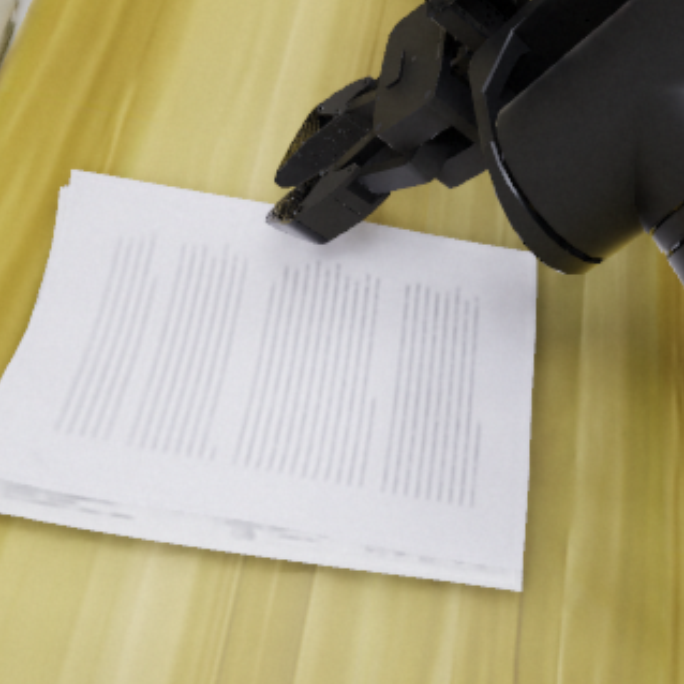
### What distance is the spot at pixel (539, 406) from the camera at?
60.4 centimetres

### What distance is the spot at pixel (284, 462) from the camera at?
55.6 centimetres

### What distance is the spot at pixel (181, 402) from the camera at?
56.8 centimetres

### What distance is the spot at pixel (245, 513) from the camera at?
53.9 centimetres

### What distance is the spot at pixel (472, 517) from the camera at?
55.0 centimetres

